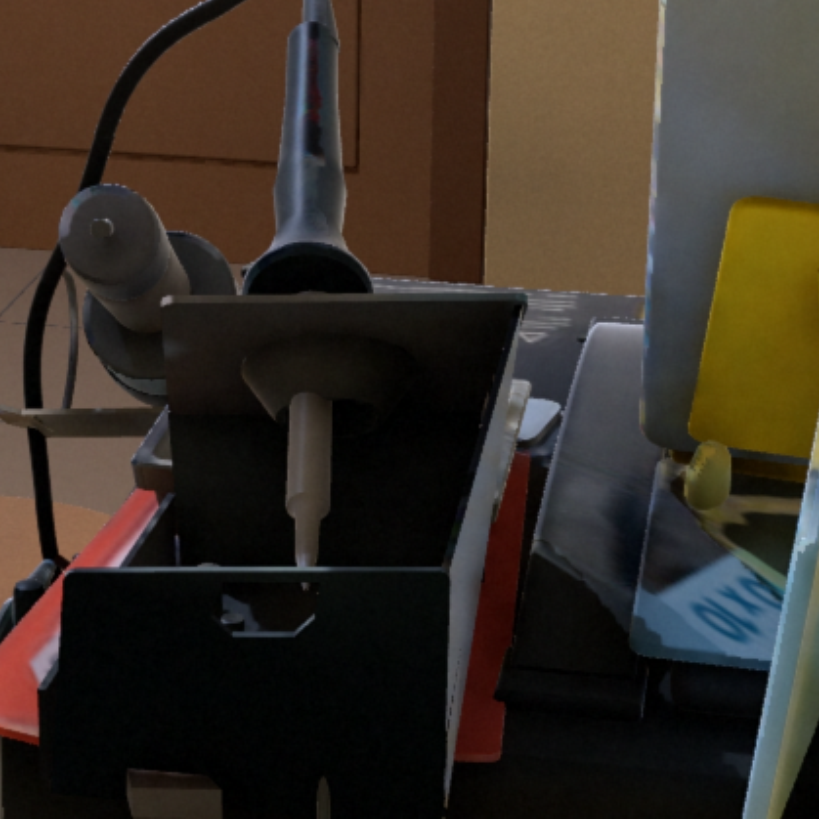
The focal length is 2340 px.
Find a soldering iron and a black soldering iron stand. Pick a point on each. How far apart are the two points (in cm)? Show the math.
Soldering iron: at (313, 81), depth ≈ 51.2 cm
Black soldering iron stand: at (431, 456), depth ≈ 47.4 cm
Gap in the image plane ≈ 8.2 cm
Depth gap = 51.2 - 47.4 = 3.8 cm
Distance = √(gap in the image plane² + depth gap²) = √(8.2² + 3.8²) = 9.0 cm
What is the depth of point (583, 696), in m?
0.430
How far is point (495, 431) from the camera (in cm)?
42.1
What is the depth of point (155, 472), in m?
0.486
